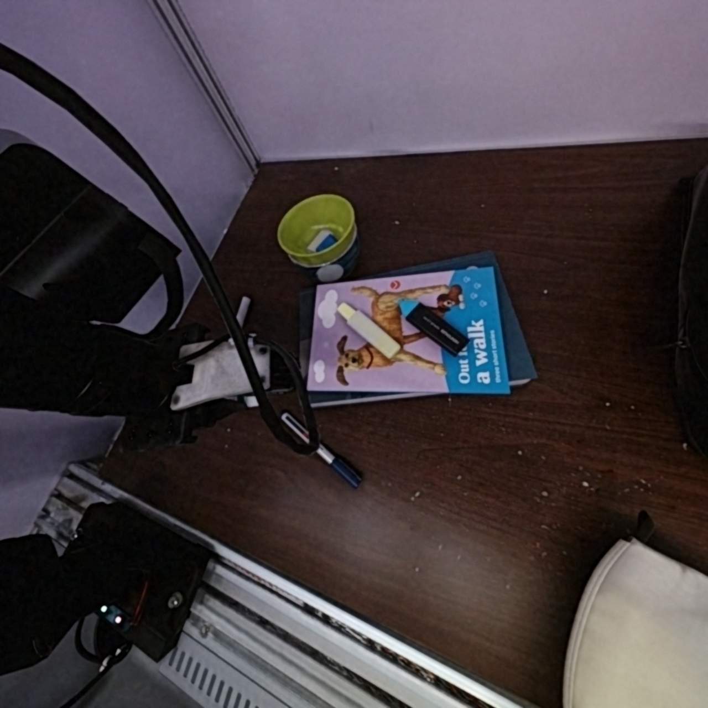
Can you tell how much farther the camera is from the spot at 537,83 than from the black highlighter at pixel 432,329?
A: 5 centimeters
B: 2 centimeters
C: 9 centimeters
C
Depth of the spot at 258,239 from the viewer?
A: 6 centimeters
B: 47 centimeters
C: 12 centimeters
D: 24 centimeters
B
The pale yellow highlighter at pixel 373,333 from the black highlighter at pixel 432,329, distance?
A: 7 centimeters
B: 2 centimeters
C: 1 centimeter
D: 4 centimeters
A
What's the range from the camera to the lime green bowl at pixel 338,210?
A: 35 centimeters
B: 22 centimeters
A
